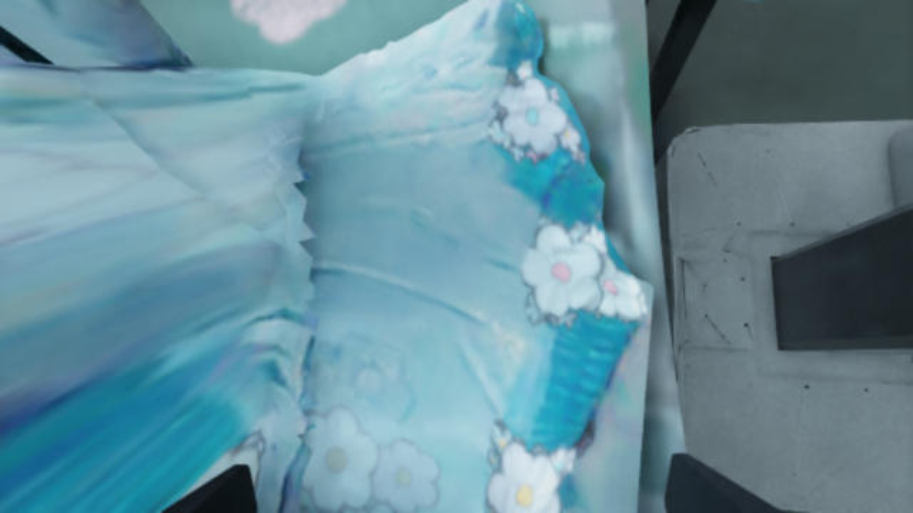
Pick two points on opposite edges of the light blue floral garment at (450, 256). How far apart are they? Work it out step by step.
Physical span ≈ 8.1 cm
Edge pixels: (310, 256), (618, 256)
Span in pixels = 618 − 310 = 308 px
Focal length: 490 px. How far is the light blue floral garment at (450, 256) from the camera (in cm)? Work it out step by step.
Distance from the camera = focal length × physical span ÷ span in pixels = 490 × 8.1 ÷ 308 = 12.9 cm
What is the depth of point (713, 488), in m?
0.09
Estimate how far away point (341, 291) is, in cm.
13.0
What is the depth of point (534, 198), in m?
0.13
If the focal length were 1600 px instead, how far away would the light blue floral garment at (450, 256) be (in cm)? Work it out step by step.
Distance from the camera = focal length × physical span ÷ span in pixels = 1600 × 8.1 ÷ 308 = 42.1 cm
